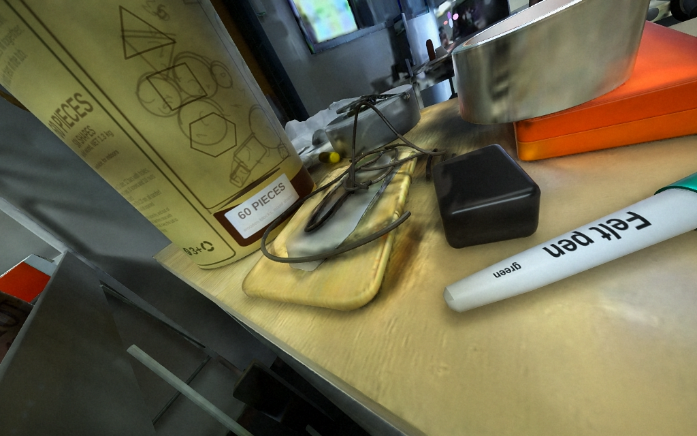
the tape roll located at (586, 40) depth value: 113 millimeters
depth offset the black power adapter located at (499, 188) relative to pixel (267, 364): -1129 millimeters
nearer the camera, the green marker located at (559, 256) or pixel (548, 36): The green marker located at (559, 256)
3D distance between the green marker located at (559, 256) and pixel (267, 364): 1468 millimeters
